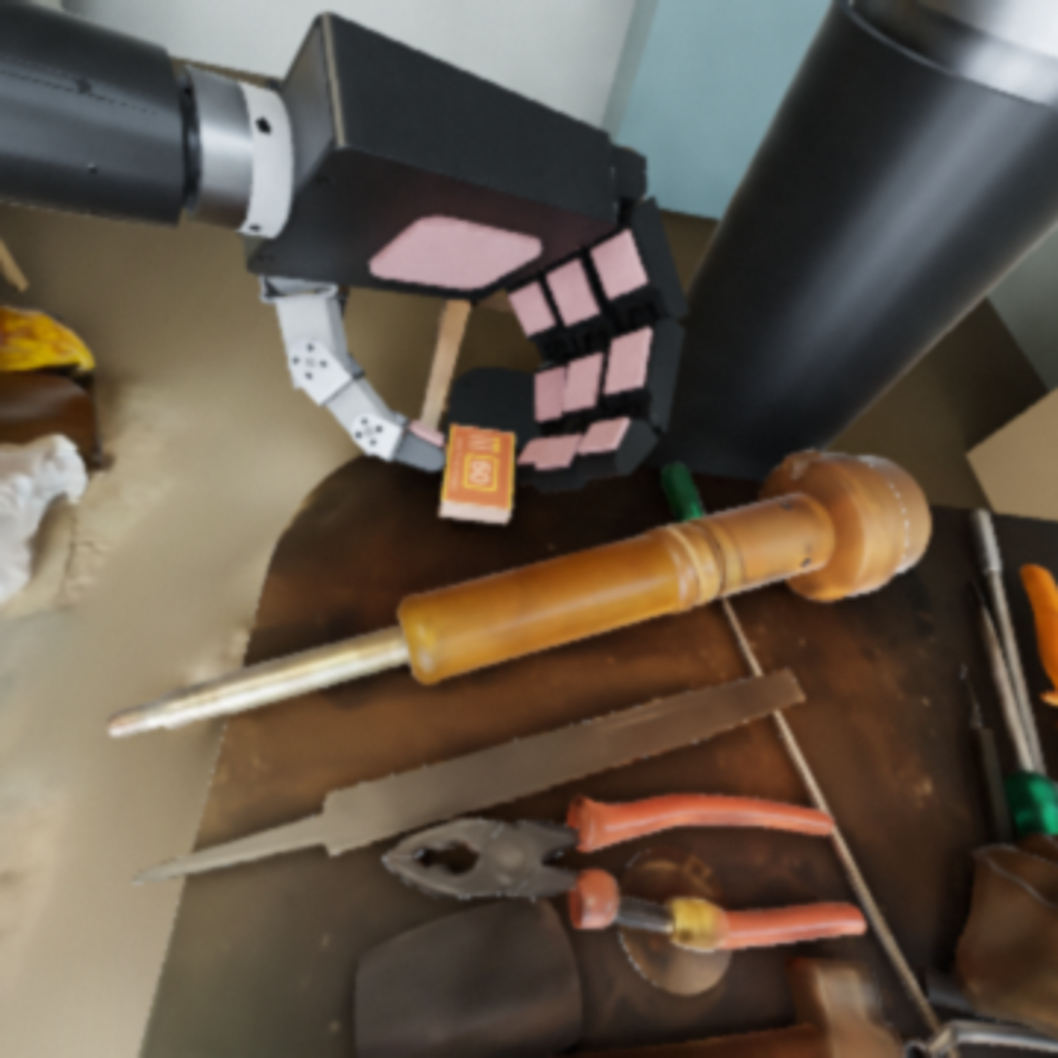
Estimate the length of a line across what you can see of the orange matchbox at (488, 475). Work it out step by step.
Physical size ≈ 4.1 cm
Edges: (444, 470), (514, 479)
Apparent size = √((514 − 444)² + (479 − 470)²) = 71 px
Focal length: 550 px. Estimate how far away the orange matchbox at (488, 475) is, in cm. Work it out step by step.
Distance = focal length × physical size / apparent size = 550 × 4.1 / 71 = 31.8 cm
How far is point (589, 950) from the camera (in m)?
0.236
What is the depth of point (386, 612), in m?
0.302
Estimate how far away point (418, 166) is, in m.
0.178
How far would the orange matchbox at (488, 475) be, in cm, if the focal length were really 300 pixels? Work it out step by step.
Distance = focal length × physical size / apparent size = 300 × 4.1 / 71 = 17.3 cm
